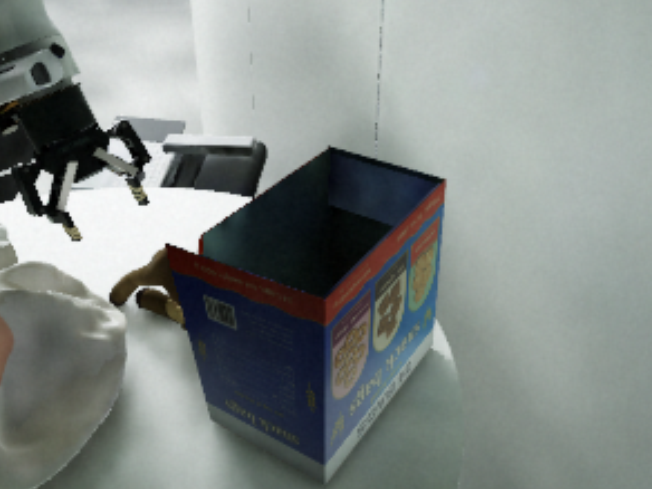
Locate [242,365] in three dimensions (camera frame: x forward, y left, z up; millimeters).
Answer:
(665, 78, -113)

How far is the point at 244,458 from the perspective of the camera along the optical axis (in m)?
0.715

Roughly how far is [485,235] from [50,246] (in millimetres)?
682

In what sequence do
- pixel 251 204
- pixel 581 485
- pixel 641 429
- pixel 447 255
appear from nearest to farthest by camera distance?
1. pixel 251 204
2. pixel 641 429
3. pixel 581 485
4. pixel 447 255

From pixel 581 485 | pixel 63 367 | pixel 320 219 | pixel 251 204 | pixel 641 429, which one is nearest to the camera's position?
pixel 251 204

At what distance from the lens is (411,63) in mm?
1296

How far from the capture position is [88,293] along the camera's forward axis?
844 mm

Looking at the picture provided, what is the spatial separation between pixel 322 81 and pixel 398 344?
114.5cm

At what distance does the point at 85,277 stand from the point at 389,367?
463 millimetres

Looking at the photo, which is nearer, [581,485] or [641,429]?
[641,429]

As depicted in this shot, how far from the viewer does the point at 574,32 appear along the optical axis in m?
0.867

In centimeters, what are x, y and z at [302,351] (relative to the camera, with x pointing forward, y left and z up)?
(60.7, 2.0, -9.2)

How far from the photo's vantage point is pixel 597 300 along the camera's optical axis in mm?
932

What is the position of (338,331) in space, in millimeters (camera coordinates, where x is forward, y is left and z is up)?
(602, -11, -74)

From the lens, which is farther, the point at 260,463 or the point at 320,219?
the point at 320,219

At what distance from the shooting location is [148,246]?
3.404 feet

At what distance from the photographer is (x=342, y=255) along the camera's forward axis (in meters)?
0.874

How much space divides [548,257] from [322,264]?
1.188 feet

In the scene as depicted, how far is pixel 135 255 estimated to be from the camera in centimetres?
101.8

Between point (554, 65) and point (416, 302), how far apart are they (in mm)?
400

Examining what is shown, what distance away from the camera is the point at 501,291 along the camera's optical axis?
115.9 cm

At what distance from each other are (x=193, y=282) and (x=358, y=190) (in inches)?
9.63

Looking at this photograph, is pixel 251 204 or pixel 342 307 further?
pixel 251 204
